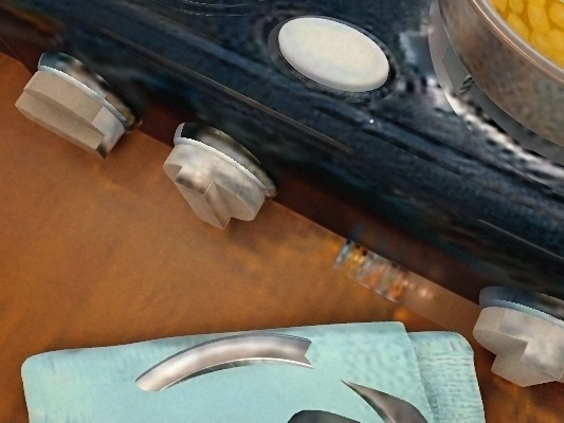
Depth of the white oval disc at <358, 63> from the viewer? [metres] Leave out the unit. 0.148
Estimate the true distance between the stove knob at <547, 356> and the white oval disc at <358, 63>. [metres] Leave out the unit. 0.082
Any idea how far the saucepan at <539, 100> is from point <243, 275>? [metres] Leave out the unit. 0.097
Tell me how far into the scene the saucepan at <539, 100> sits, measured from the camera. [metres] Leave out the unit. 0.115
